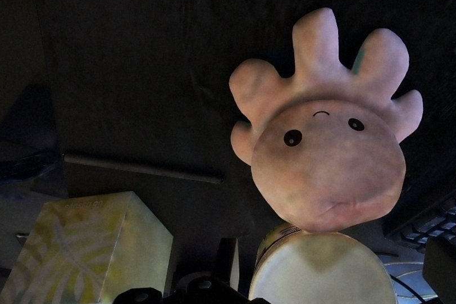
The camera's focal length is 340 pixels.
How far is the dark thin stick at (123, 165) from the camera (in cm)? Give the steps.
True size ≈ 15.8 cm
Edge pixels: (61, 157), (223, 180)
Size in pixels = √((223 − 61)² + (180 − 157)²) = 164 px
Distance from the camera = focal length × true size / size in pixels = 340 × 15.8 / 164 = 32.8 cm
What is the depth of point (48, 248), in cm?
35.3
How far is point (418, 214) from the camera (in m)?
0.400
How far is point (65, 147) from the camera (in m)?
0.328
